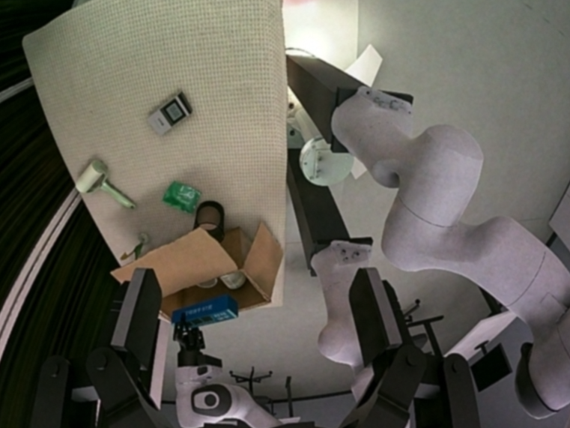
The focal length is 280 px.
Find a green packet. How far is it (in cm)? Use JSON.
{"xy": [174, 198], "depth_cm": 76.0}
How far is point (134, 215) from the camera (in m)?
0.81
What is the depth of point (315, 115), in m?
0.76
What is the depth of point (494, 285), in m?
0.27
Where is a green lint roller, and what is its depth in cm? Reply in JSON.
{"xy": [95, 174], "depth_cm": 65.1}
